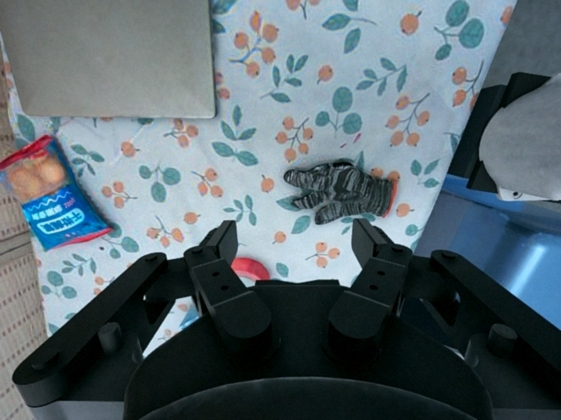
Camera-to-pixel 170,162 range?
The distance between the lens and pixel 170,162 is 40.4 cm.
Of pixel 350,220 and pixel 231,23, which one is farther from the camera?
Between pixel 231,23 and pixel 350,220, the more distant from the lens is pixel 350,220.
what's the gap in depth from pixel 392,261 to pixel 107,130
The depth of pixel 107,130 minus the depth of pixel 392,261 comes out to 29.8 cm.
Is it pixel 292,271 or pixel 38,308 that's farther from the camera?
In this photo, of pixel 292,271 and pixel 38,308, the more distant one is pixel 38,308.
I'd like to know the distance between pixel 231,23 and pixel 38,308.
The vector from pixel 231,23 to pixel 38,308 has a length of 79.1 cm.
